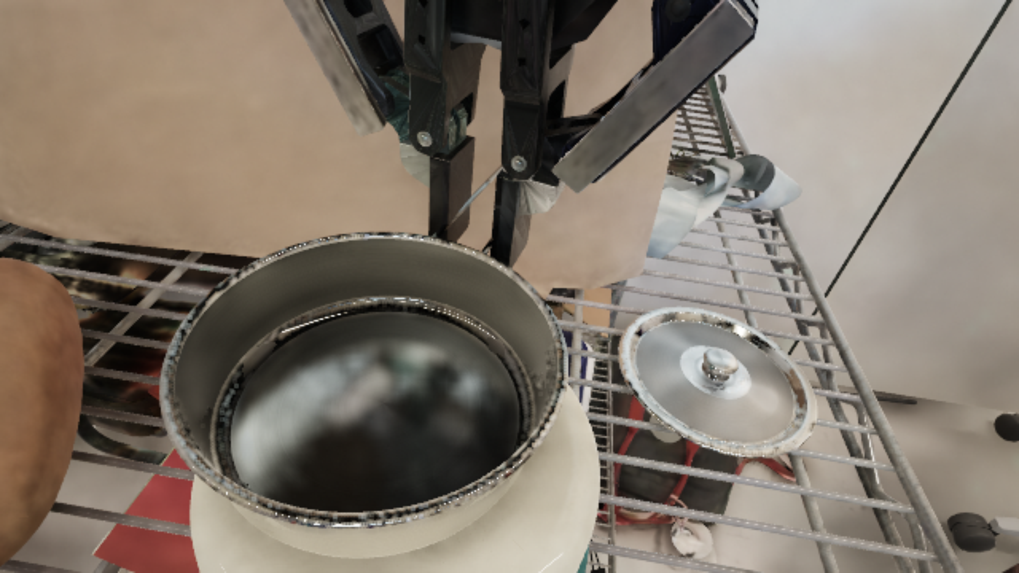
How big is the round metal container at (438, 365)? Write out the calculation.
Physical size ≈ 9.4 cm
Edges: (185, 461), (557, 320)
Size in the image = √((557 − 185)² + (461 − 320)²) = 398 px
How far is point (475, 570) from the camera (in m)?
0.133
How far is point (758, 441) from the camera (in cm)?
24.4
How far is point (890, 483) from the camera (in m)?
1.069
